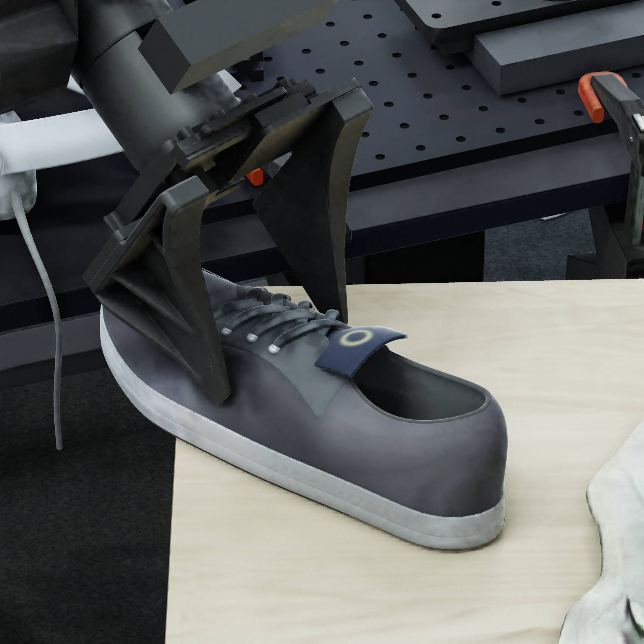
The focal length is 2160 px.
Input: What is the direct line distance between the spot at (x=112, y=580) and the spot at (x=168, y=601)? (Unit: mm) Just the number.
Output: 1269
Input: depth from camera for the spot at (x=168, y=601)
(Unit: mm) Just the number.
Output: 956
Input: Is the spot at (x=45, y=444) nearer to the point the photo was taken from than the spot at (x=276, y=494)?
Output: No
Input: From the camera's point of view, is the spot at (x=204, y=95) more than 460 mm away?
Output: Yes
Input: Is the spot at (x=263, y=460) nearer the camera than the spot at (x=112, y=580), or is it the reverse?
Output: spot at (x=263, y=460)
